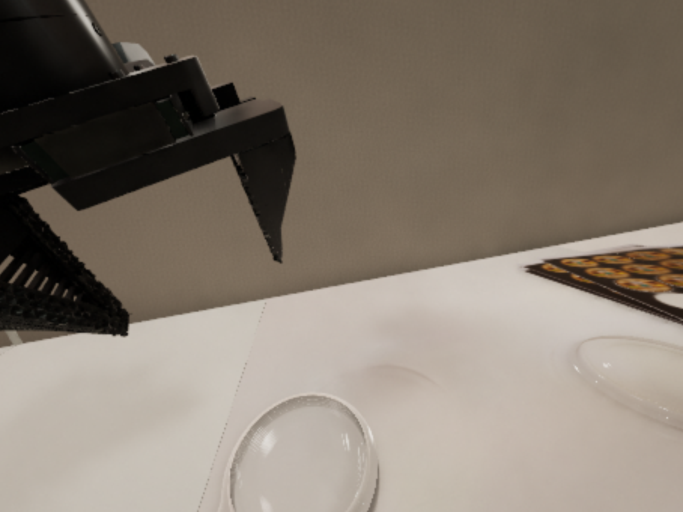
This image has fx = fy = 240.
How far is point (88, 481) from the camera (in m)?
0.275
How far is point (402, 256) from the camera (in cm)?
67.7
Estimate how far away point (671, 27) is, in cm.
56.9
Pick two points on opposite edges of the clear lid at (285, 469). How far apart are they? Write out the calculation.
Physical size ≈ 14.6 cm
Endpoints: (225, 469), (377, 469)
Apparent size = 377 − 225 = 152 px
